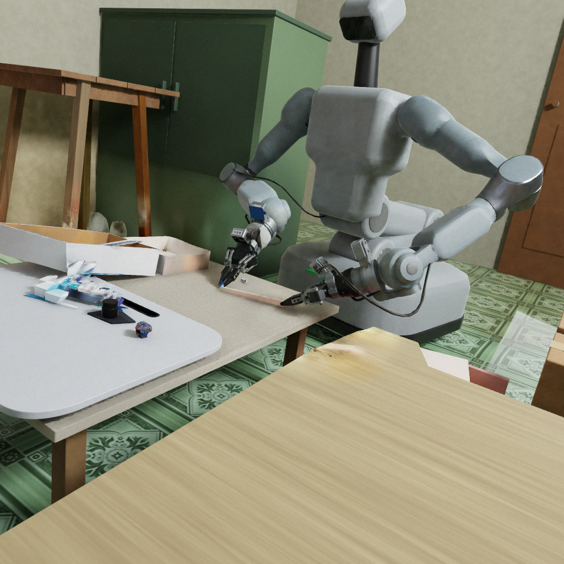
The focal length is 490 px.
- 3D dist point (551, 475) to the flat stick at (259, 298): 0.74 metres.
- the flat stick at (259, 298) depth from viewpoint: 1.21 metres.
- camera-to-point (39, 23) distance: 2.11 metres.
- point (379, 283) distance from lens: 1.07 metres.
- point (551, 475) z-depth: 0.62 metres.
